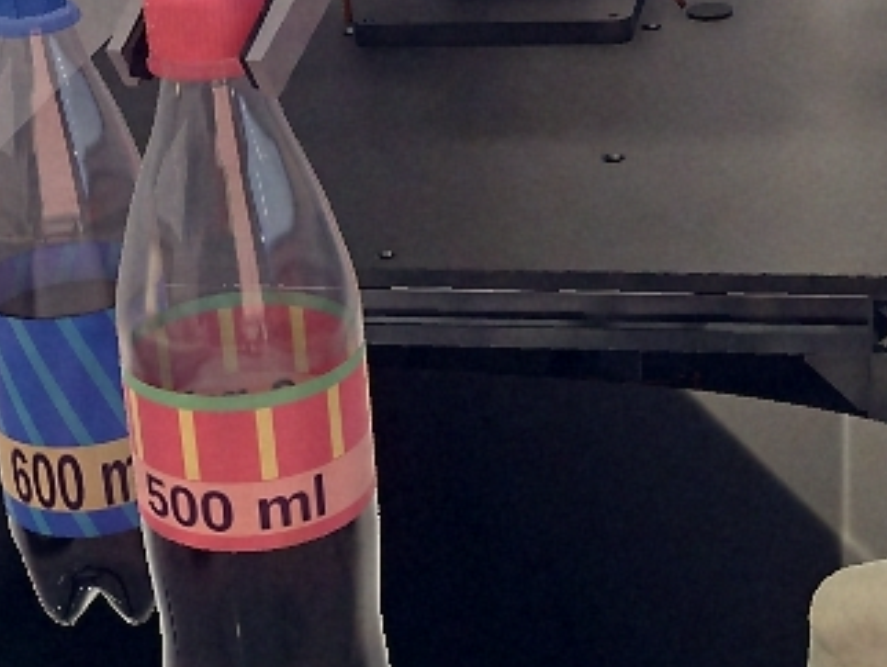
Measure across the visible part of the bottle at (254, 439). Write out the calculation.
True size ~ 6.2 cm
Endpoints: (132, 450), (371, 430)
Size in the image = sqrt((371 - 132)**2 + (450 - 430)**2) = 240 px
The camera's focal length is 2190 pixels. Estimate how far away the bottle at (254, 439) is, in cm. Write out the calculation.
Depth = focal length * true size / size in the image = 2190 * 6.2 / 240 = 56.6 cm
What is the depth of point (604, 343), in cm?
101.1
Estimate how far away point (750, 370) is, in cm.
117.4
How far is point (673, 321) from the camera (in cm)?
100.8
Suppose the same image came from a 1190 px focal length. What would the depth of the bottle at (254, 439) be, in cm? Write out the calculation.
Depth = focal length * true size / size in the image = 1190 * 6.2 / 240 = 30.7 cm
